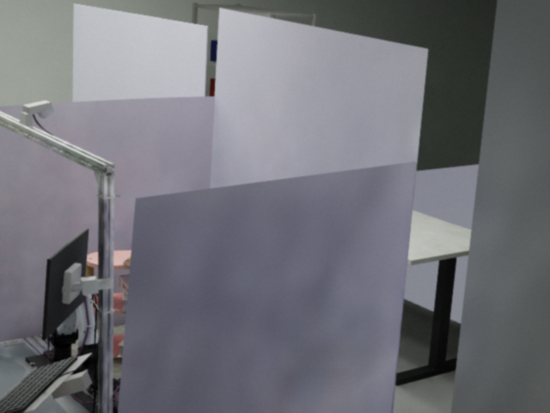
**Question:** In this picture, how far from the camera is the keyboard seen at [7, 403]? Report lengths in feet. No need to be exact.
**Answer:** Along the camera's viewing axis, the keyboard seen at [7, 403] is 8 feet out.

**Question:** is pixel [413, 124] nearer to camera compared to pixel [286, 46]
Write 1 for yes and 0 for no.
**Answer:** 1

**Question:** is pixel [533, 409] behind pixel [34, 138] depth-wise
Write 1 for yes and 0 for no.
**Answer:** 1

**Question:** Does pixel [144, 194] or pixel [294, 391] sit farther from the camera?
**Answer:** Ranking pixel [144, 194] and pixel [294, 391] by depth, the farther comes out as pixel [144, 194].

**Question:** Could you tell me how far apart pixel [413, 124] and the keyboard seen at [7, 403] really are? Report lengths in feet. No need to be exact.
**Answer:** A string stretched from pixel [413, 124] to the keyboard seen at [7, 403] would measure 5 feet.

